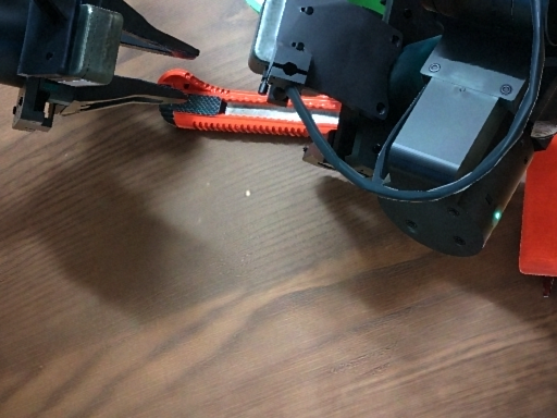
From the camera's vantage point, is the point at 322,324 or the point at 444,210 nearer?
the point at 444,210

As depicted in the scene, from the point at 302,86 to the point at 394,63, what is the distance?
0.223 ft

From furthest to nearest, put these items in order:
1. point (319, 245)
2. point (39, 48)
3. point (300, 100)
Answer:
1. point (319, 245)
2. point (39, 48)
3. point (300, 100)

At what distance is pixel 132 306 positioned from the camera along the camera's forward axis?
902 millimetres

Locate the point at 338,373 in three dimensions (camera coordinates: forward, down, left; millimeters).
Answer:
(837, 96, -35)

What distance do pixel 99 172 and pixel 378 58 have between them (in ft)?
0.82

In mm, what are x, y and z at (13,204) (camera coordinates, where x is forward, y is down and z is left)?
(958, -3, 177)

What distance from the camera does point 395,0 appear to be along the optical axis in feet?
2.58

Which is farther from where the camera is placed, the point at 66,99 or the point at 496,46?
the point at 66,99

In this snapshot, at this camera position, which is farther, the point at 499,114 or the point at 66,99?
the point at 66,99

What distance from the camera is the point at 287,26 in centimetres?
75.6

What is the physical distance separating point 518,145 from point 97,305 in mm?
339

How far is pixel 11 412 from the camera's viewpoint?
91.3cm

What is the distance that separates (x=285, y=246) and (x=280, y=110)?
87 mm

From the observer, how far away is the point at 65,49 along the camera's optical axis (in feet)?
2.59

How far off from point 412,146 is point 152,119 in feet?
1.03

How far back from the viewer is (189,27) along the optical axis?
3.104 ft

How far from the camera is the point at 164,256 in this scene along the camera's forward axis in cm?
90.3

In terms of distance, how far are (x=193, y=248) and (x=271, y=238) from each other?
0.174ft

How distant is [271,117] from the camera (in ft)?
2.94

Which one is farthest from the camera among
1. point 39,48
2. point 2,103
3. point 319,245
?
point 2,103

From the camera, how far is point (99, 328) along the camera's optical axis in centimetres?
90.6

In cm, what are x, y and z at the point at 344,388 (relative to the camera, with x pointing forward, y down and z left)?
(83.3, 10.4, -3.8)
